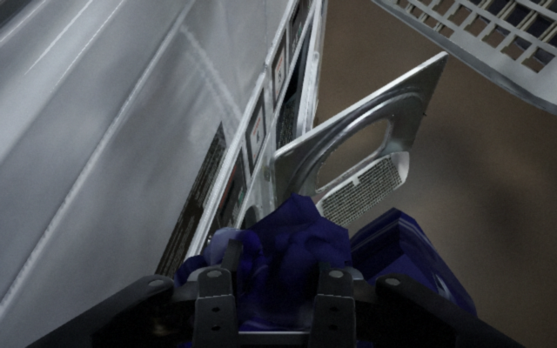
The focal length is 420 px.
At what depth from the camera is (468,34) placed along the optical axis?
0.17 metres

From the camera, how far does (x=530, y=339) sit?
1544mm

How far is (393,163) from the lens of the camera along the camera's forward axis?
133.7 cm

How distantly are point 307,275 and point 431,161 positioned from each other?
1972 mm

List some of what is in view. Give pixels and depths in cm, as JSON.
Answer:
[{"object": "machine door", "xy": [307, 86], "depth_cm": 104.3}]

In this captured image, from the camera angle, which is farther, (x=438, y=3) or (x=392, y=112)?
(x=392, y=112)

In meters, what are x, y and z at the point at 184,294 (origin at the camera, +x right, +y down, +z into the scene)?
(-0.032, 0.042, 0.144)

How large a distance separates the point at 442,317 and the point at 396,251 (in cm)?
8.6

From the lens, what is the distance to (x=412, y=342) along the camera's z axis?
139mm

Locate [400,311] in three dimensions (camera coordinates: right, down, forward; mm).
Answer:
(40, 45, 138)

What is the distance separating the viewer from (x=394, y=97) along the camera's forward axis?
42.14 inches

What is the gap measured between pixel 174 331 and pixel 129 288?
0.84 inches

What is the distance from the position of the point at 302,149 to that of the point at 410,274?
78.5 cm

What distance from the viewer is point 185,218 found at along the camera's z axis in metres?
0.51

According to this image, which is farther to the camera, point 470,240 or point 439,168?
point 439,168

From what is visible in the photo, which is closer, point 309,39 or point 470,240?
point 309,39

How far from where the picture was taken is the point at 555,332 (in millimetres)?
1558

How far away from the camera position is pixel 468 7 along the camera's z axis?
17.3cm
